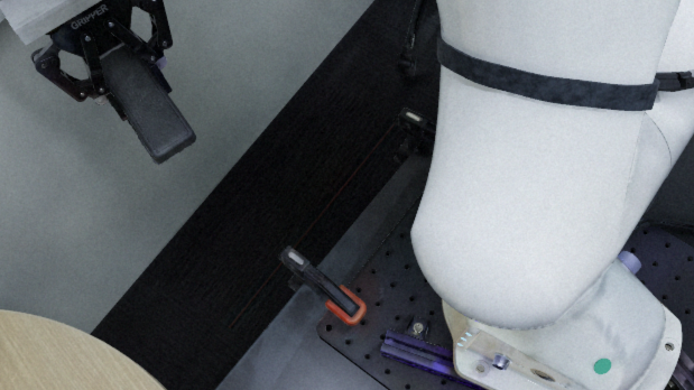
**Question:** The point at (213, 269) is how far from the camera?
[A] 1.69 m
[B] 5.98 m
[C] 3.18 m
**Answer:** A

**Question:** What's the camera depth reading for the point at (669, 5)?
[A] 0.58 m
[B] 0.34 m
**Answer:** B

**Question:** More than 0.7 m between the camera and the point at (582, 40)?
[A] No
[B] Yes
**Answer:** A

**Question:** Pick the farther one: the point at (415, 20) or the point at (108, 108).
[A] the point at (415, 20)
[B] the point at (108, 108)
**Answer:** A

**Question:** If I'm looking through this camera, how far away is the point at (196, 312)?
[A] 0.81 m
[B] 1.65 m
**Answer:** B

**Question:** What depth does the camera see the point at (257, 175) at?
[A] 0.79 m
[B] 0.53 m
[C] 1.77 m
[D] 1.18 m
**Answer:** C

**Question:** I'd like to know the distance between the point at (213, 269) and the point at (669, 5).
[A] 1.44 m
[B] 0.98 m
**Answer:** A

